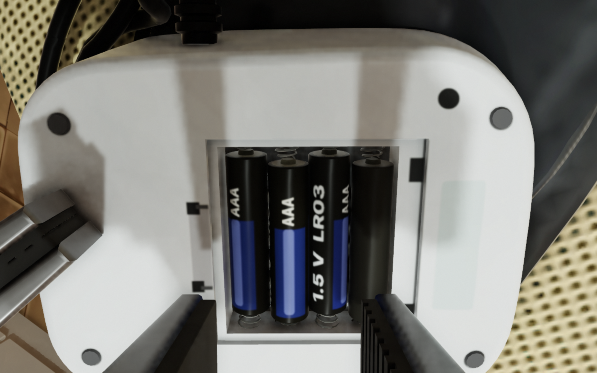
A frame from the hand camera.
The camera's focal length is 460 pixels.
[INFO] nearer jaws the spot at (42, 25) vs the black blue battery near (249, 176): the black blue battery near (249, 176)
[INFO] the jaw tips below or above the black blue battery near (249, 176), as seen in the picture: below
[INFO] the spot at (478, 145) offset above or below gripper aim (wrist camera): up: 4cm
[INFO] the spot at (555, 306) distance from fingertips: 10cm
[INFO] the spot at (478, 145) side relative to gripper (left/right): right
